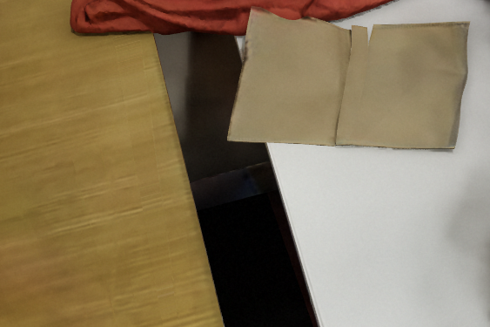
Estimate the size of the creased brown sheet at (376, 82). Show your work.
Physical size ≈ 22.3 cm
Edge pixels: (240, 73), (463, 89)
Apparent size = sqrt((463 - 240)^2 + (89 - 73)^2) = 224 px
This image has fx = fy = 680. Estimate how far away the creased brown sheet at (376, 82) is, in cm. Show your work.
Depth = focal length * physical size / apparent size = 680 * 22.3 / 224 = 67.7 cm
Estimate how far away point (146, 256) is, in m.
0.600
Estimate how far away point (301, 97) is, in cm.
69.6
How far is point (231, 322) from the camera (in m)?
1.326
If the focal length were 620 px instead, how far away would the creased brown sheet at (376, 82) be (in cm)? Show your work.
Depth = focal length * physical size / apparent size = 620 * 22.3 / 224 = 61.7 cm
